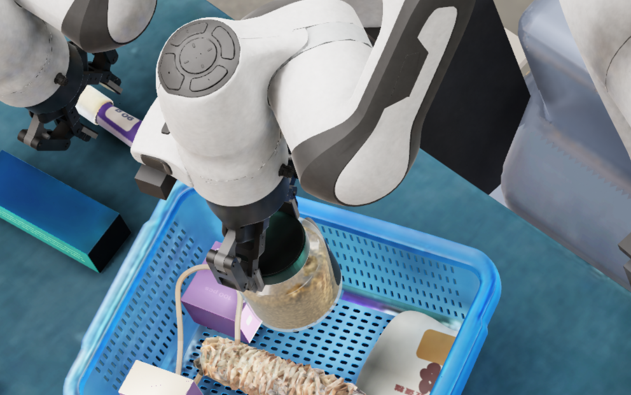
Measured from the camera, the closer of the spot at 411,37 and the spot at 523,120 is the spot at 411,37.
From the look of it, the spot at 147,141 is 8.1 feet from the camera.
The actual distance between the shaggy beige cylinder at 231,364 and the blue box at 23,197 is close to 1.0 feet.
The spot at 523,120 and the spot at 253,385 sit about 1.6 feet from each other.
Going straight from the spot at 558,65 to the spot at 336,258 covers 1.0 feet.
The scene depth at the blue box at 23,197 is 9.5 feet.
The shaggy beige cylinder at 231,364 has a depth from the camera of 8.9 feet.
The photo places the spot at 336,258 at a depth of 9.0 feet.
